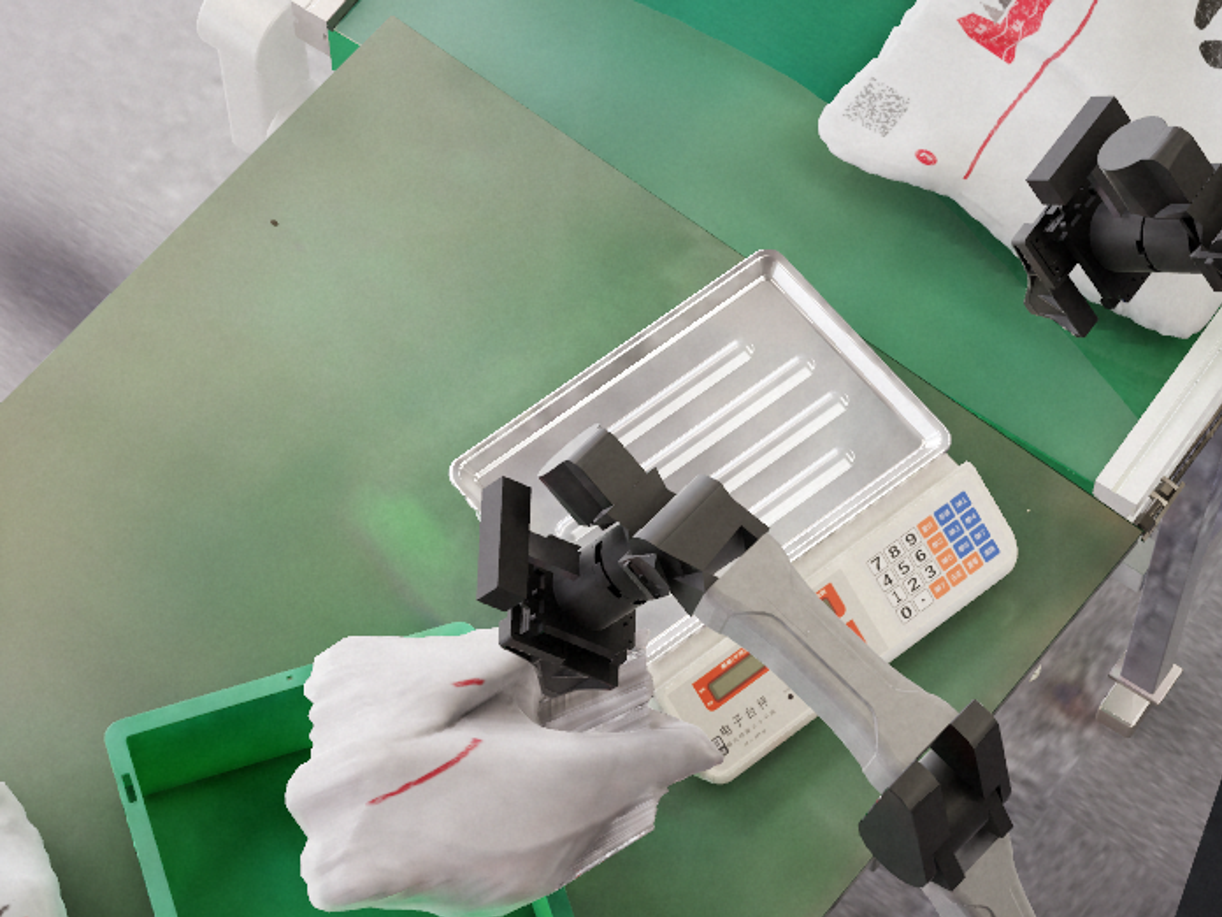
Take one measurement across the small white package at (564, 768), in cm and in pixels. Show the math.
Real size ≈ 32.6 cm
Edge pixels: (287, 785), (723, 759)
Size in the image = sqrt((723 - 287)^2 + (785 - 759)^2) = 437 px
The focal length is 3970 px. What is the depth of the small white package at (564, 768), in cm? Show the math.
Depth = focal length * real size / size in the image = 3970 * 32.6 / 437 = 296.2 cm
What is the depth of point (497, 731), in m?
2.865
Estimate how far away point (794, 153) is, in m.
3.459
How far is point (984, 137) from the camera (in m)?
3.364
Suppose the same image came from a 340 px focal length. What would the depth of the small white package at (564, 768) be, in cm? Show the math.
Depth = focal length * real size / size in the image = 340 * 32.6 / 437 = 25.4 cm
